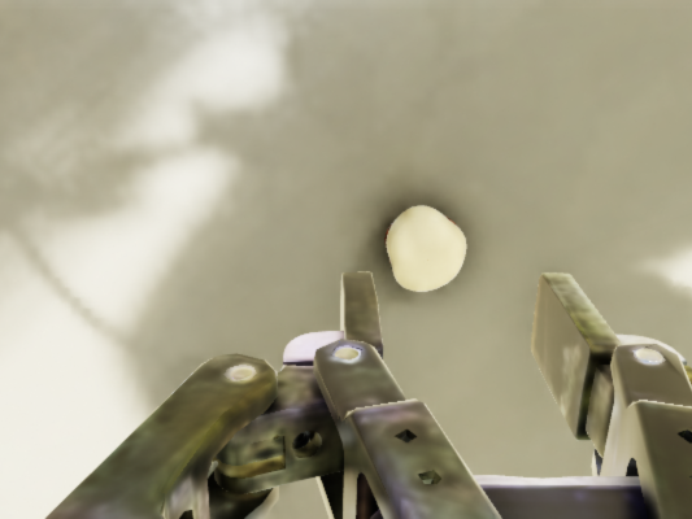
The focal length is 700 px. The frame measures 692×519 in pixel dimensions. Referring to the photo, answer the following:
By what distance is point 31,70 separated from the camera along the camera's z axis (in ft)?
0.62

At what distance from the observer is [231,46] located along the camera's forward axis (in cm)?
18.8

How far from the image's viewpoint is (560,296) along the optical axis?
0.15 meters

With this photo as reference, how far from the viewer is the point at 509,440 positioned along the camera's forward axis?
0.24 meters

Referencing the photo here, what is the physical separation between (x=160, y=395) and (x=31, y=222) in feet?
0.22

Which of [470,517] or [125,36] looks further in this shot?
[125,36]

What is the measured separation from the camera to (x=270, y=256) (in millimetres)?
211

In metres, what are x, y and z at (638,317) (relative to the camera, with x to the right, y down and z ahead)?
(0.092, 0.018, 0.221)

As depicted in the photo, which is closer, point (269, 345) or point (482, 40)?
point (482, 40)

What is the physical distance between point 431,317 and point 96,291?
10.4cm

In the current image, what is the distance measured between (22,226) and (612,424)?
0.17 meters

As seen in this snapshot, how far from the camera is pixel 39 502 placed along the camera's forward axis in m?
0.25

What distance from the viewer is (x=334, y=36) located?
187mm

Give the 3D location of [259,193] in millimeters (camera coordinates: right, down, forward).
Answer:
(-25, -19, 204)

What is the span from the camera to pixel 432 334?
22.2 cm

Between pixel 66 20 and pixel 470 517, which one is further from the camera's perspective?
pixel 66 20

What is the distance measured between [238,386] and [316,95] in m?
0.10

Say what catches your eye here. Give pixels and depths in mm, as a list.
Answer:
- yellow candy (418, 235): 198 mm
